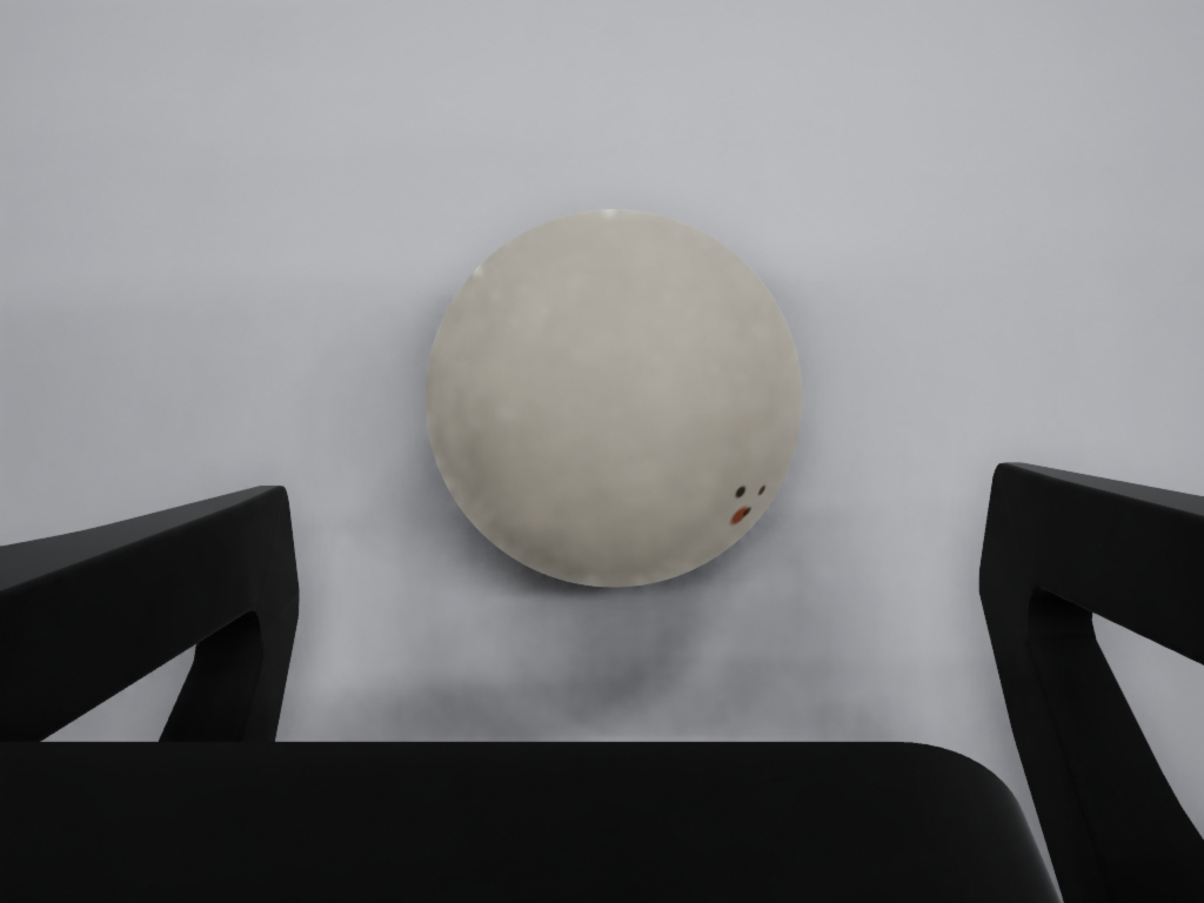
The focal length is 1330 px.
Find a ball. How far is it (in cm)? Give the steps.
Position in the image: (601, 402)
Edge pixels: (480, 264), (747, 531)
Apparent size = sqrt((747 - 480)**2 + (531 - 264)**2) = 378 px
Real size ~ 3.8 cm
Depth = focal length * real size / apparent size = 1330 * 3.8 / 378 = 13.4 cm
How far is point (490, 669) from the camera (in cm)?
15.1
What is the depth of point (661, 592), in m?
0.155
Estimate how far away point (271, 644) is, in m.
0.124
